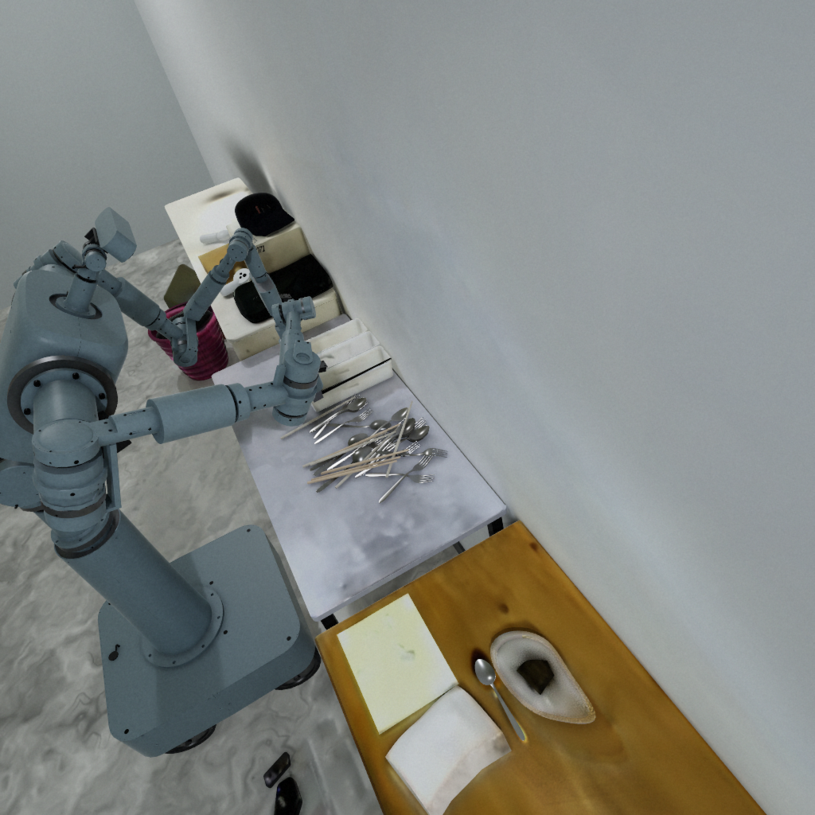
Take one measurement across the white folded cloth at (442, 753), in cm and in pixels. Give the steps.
Physical span ≈ 17.3 cm
Endpoints: (407, 787), (486, 714)
Apparent span = √((486 − 407)² + (787 − 714)²) = 108 px
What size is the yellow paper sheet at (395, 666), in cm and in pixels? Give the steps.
Physical span ≈ 20.9 cm
Endpoints: (367, 616), (419, 709)
Apparent span = √((419 − 367)² + (709 − 616)²) = 107 px
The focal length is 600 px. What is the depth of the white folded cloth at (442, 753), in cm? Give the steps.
Distance = focal length × physical span / apparent span = 600 × 17.3 / 108 = 96.1 cm
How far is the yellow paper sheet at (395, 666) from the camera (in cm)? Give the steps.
Distance = focal length × physical span / apparent span = 600 × 20.9 / 107 = 117.2 cm
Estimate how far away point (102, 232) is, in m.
1.07
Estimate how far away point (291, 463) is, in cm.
159.5
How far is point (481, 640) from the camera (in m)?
1.14
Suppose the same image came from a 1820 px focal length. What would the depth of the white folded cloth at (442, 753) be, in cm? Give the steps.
Distance = focal length × physical span / apparent span = 1820 × 17.3 / 108 = 291.5 cm
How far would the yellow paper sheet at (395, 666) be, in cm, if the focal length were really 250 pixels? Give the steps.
Distance = focal length × physical span / apparent span = 250 × 20.9 / 107 = 48.8 cm
